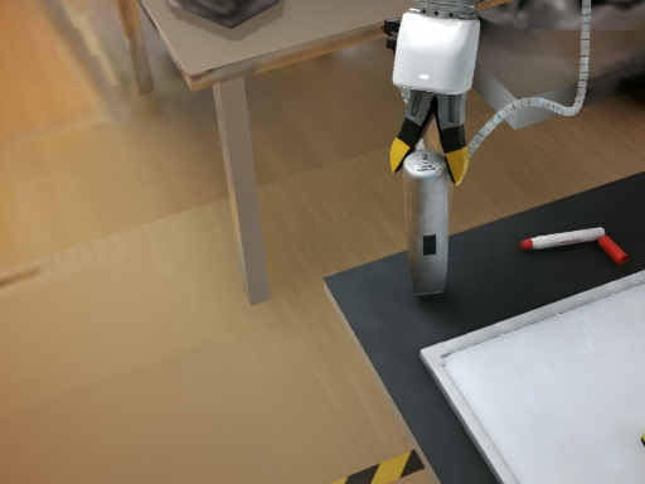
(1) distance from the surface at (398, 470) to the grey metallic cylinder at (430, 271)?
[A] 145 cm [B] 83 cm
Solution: B
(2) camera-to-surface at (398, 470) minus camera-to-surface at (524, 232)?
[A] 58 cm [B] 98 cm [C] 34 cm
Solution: A
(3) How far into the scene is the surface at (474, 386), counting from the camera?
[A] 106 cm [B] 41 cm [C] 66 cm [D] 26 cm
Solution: A
